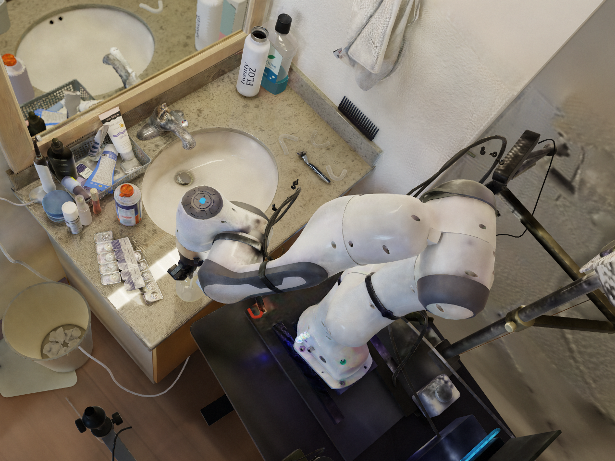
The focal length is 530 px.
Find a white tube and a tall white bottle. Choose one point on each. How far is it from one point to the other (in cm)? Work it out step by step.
White tube: pixel (114, 128), depth ≈ 143.2 cm
Tall white bottle: pixel (253, 55), depth ≈ 152.8 cm
Difference in the image plane ≈ 43.1 cm
Depth difference = 152.8 − 143.2 = 9.6 cm
Distance = √(difference in the image plane² + depth difference²) = √(43.1² + 9.6²) = 44.2 cm
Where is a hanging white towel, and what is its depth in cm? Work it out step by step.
Pixel: (375, 53)
Opposite edges: (347, 28), (404, 51)
Apparent size = √((404 − 347)² + (51 − 28)²) = 61 px
True size ≈ 16.0 cm
Distance from the camera = focal length × true size ÷ apparent size = 530 × 16.0 ÷ 61 = 139.0 cm
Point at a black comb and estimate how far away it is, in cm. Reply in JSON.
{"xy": [352, 119], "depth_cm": 165.8}
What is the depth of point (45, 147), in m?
1.338
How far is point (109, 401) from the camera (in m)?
2.048
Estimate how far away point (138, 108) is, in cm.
150.8
